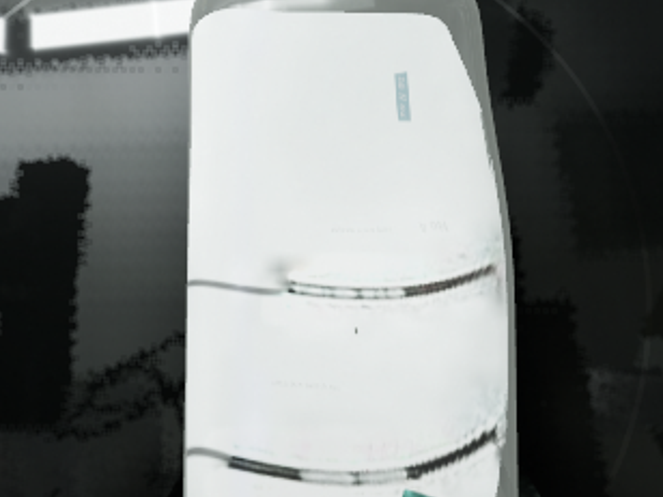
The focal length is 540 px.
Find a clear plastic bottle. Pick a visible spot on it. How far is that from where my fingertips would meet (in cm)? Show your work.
Where the fingertips would meet: at (352, 472), depth ≈ 14.0 cm
Clear plastic bottle: at (379, 179), depth ≈ 11.1 cm
Ahead = object depth - fingertip depth = 11.1 - 14.0 = -2.9 cm
Right of the fingertips ≈ 0.5 cm
Down from the fingertips ≈ -7.4 cm
Distance = √(ahead² + right² + down²) = √((-2.9)² + 0.5² + (-7.4)²) = 8.0 cm
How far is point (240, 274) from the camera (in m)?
0.104
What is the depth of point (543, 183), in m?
0.163
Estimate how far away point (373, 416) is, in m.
0.101
